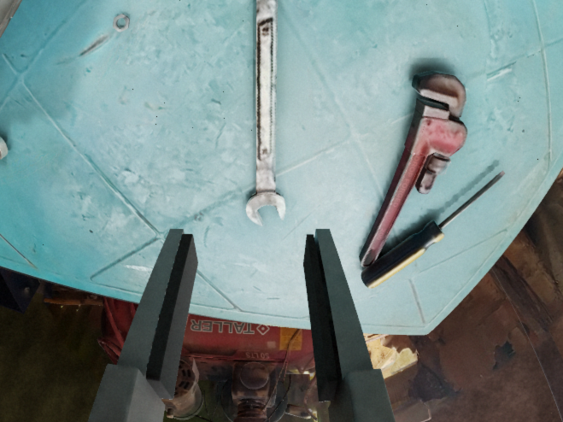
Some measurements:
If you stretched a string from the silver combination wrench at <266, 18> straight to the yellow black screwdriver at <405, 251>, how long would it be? Approximately 0.221 meters
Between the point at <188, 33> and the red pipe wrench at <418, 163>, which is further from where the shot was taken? The red pipe wrench at <418, 163>
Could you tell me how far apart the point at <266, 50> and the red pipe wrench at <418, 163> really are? Approximately 0.135 meters
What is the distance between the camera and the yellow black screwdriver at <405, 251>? Approximately 0.273 meters
